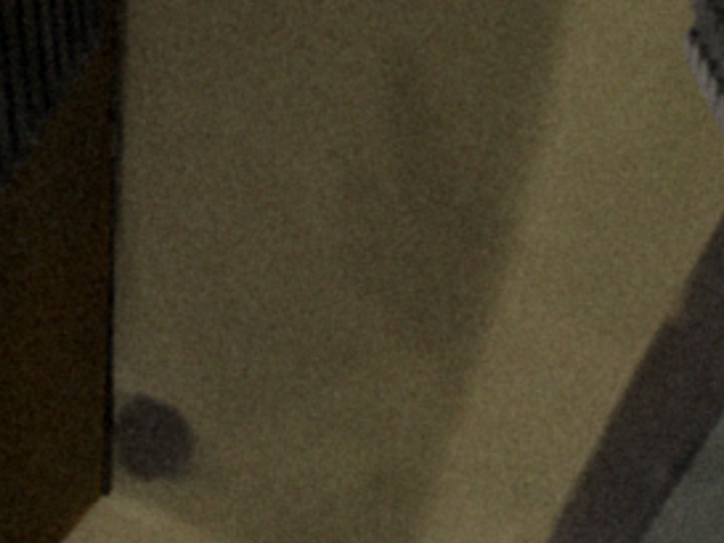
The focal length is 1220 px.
the surface at [234, 72] depth from viewpoint: 32.3 cm.
greater camera distance (the surface at [637, 147], the surface at [351, 205]): The surface at [351, 205].
deeper object, the surface at [226, 425] vs the surface at [75, 149]: The surface at [226, 425].
the surface at [94, 470] camera depth: 45.3 cm.
